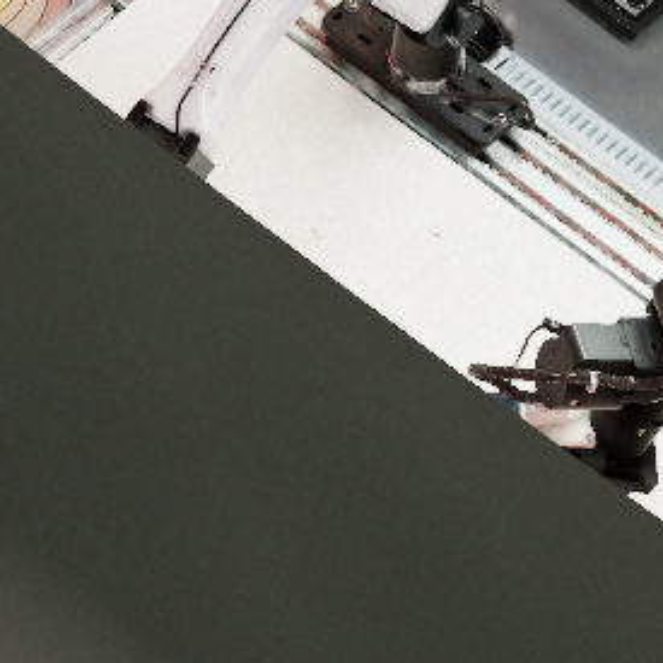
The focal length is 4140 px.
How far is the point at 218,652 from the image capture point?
9.357 feet

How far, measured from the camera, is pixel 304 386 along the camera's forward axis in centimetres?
252.8

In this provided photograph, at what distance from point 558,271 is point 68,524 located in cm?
86.1

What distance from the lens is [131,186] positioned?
99.34 inches

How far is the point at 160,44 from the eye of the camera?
3.749 meters

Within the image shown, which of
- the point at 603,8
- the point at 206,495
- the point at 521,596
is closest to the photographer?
the point at 521,596

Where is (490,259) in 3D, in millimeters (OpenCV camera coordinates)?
(140, -63, 3641)

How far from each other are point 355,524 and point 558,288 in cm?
106.2

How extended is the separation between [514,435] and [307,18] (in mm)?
1444

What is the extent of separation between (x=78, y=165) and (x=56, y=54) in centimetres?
122.4

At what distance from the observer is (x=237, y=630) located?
9.221ft

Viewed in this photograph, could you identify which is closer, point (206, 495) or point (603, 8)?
point (206, 495)

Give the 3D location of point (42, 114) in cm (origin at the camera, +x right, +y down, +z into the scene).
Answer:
(-17.8, -13.3, 254.6)

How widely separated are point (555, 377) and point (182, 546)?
510mm

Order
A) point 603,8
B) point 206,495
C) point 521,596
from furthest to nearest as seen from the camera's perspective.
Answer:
point 603,8 > point 206,495 > point 521,596

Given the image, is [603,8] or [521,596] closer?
[521,596]

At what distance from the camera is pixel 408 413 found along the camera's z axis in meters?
2.461

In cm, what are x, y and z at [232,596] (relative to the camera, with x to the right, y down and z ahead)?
(-6.7, 17.9, 278.4)

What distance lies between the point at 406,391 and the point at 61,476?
1.547 feet

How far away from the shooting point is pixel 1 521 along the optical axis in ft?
9.738

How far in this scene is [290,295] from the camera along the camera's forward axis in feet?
8.104

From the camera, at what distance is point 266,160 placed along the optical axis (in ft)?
12.081

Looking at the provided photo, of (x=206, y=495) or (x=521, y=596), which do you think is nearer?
(x=521, y=596)
